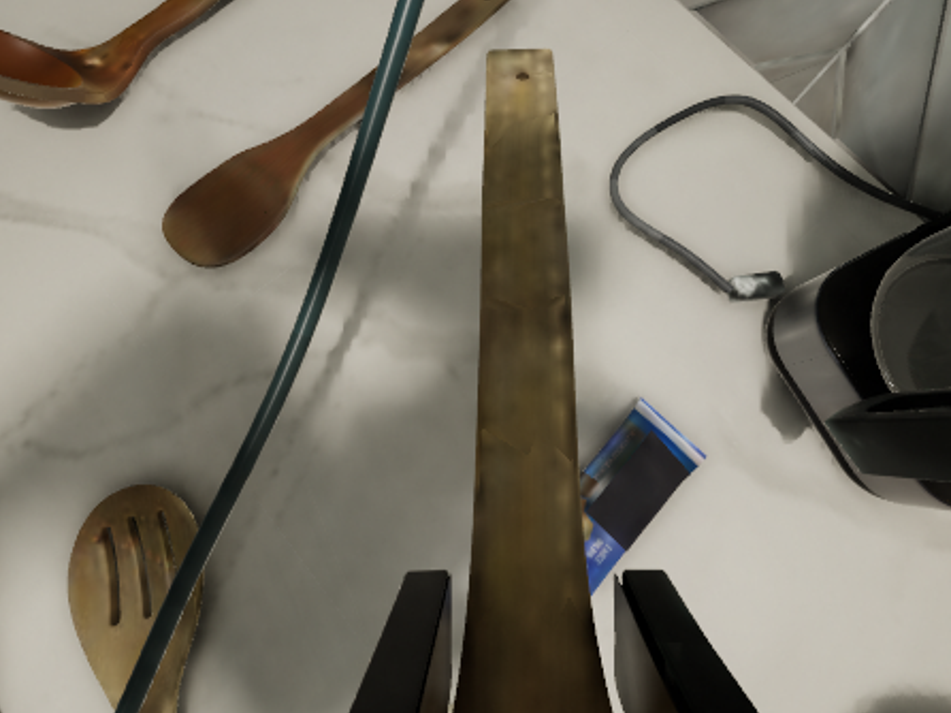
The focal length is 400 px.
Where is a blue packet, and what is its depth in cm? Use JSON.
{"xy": [627, 509], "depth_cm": 22.0}
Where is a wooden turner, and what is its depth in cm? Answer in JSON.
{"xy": [514, 607], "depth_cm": 6.8}
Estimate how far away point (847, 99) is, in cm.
27.8
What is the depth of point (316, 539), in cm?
22.1
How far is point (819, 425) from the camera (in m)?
0.241
